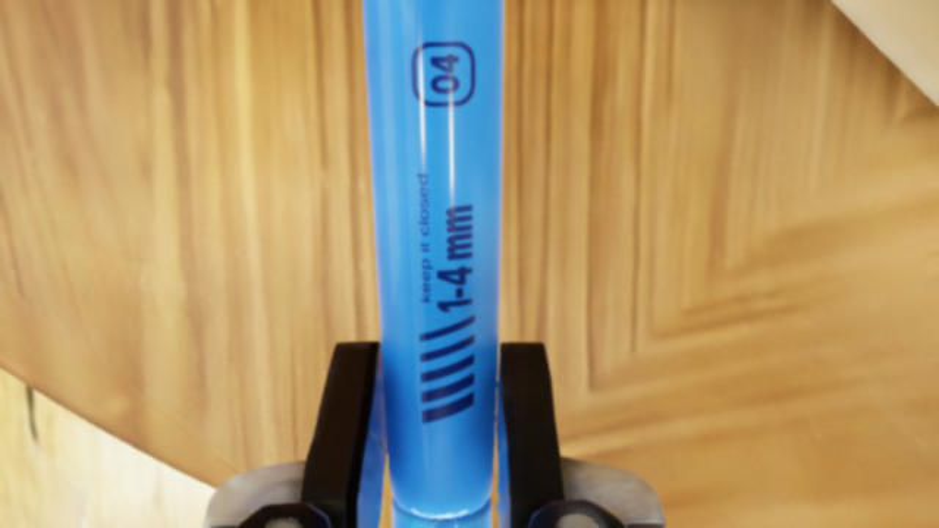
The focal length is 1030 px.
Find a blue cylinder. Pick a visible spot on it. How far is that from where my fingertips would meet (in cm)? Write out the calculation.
Where the fingertips would meet: at (441, 397), depth ≈ 15.9 cm
Blue cylinder: at (435, 172), depth ≈ 13.3 cm
Ahead = object depth - fingertip depth = 13.3 - 15.9 = -2.6 cm
Right of the fingertips ≈ 0.0 cm
Down from the fingertips ≈ -3.3 cm
Total distance = √(ahead² + right² + down²) = √((-2.6)² + 0.0² + (-3.3)²) = 4.2 cm
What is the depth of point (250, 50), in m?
0.224
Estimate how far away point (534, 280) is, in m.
0.241
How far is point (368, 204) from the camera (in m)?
0.235
